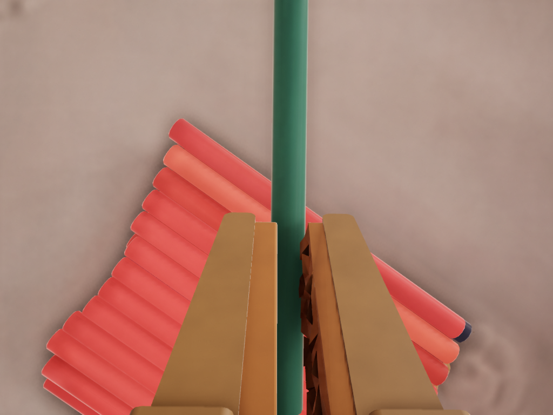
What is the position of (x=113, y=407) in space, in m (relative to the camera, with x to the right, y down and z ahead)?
(-0.035, 0.042, 0.101)

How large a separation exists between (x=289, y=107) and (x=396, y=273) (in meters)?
0.050

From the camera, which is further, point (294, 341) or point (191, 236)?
point (191, 236)

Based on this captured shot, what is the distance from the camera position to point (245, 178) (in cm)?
9.9

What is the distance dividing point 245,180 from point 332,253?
45mm

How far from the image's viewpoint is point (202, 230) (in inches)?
3.93

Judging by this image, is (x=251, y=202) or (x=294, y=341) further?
(x=251, y=202)

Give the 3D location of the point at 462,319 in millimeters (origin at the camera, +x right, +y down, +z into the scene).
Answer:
(40, 24, 102)

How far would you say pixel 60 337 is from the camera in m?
0.101

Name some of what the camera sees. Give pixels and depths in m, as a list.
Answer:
- orange stick [197,167]: 0.099 m
- red stick [187,289]: 0.100 m

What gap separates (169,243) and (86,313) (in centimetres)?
2.3

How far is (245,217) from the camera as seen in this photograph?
0.065m

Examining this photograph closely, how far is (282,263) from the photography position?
0.068 meters

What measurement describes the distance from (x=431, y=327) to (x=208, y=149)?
61 mm

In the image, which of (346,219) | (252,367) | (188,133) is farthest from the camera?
(188,133)

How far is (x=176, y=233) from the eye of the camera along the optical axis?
102 millimetres

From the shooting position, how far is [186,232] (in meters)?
0.100

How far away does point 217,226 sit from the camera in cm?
10.0
